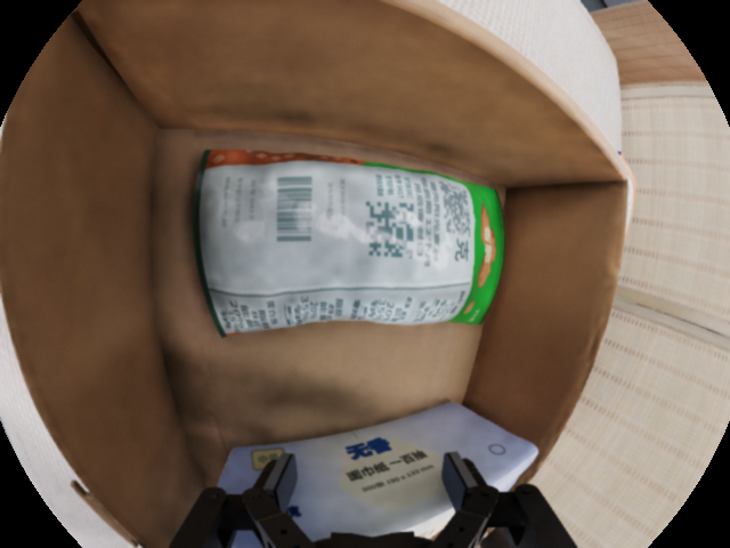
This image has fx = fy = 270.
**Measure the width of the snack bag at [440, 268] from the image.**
approximately 3.2 inches

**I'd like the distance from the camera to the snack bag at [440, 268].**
approximately 5.4 inches

